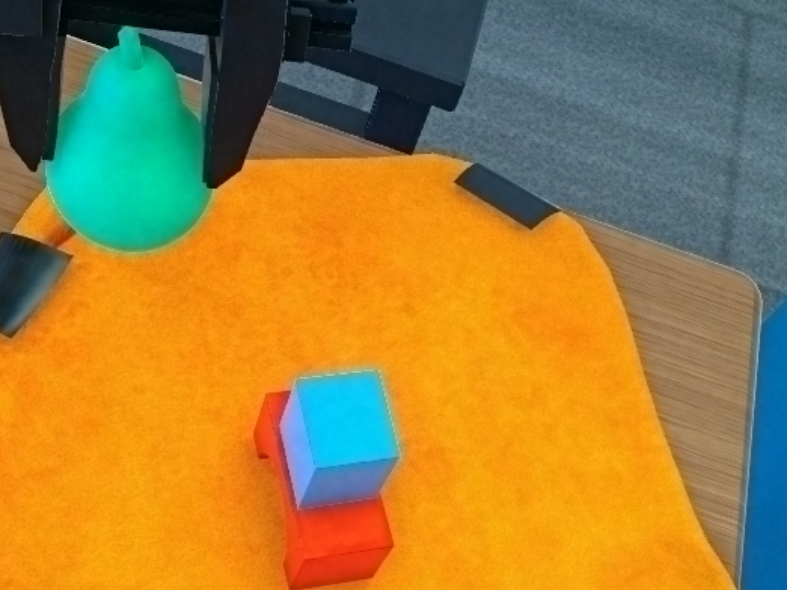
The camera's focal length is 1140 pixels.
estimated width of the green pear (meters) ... 0.04
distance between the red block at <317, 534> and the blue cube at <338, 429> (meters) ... 0.04
